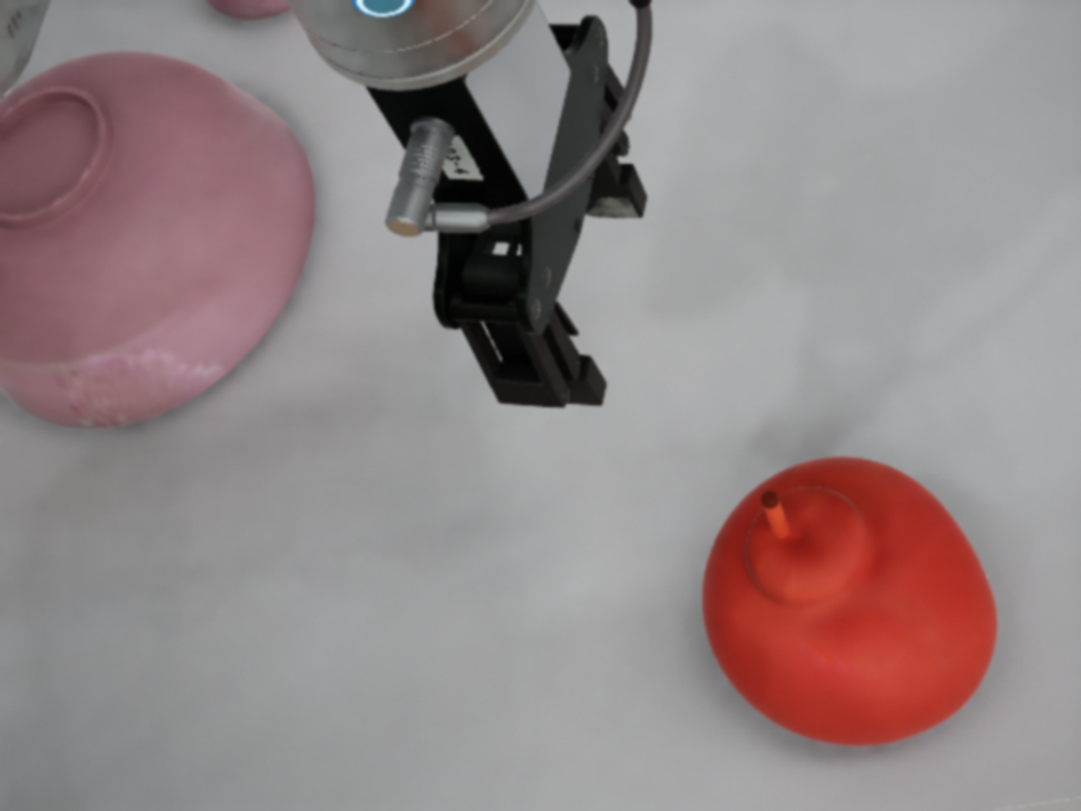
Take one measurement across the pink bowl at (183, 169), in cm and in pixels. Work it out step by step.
Actual span ~ 13.3 cm
Edges: (157, 54), (157, 415)
Span in the image = 415 - 54 = 361 px
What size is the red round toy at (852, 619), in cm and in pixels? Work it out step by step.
Actual span ~ 8.3 cm
Edges: (778, 471), (911, 736)
Span in the image = sqrt((911 - 778)**2 + (736 - 471)**2) = 297 px
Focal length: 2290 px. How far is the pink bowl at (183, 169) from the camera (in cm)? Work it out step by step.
Depth = focal length * actual span / span in the image = 2290 * 13.3 / 361 = 84.4 cm
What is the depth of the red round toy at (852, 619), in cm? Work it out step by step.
Depth = focal length * actual span / span in the image = 2290 * 8.3 / 297 = 64.0 cm
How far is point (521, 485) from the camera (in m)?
0.77
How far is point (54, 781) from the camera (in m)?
0.79
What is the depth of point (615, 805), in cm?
70.2
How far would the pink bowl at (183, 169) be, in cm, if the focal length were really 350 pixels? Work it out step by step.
Depth = focal length * actual span / span in the image = 350 * 13.3 / 361 = 12.9 cm
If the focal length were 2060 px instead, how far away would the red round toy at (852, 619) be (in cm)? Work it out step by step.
Depth = focal length * actual span / span in the image = 2060 * 8.3 / 297 = 57.6 cm
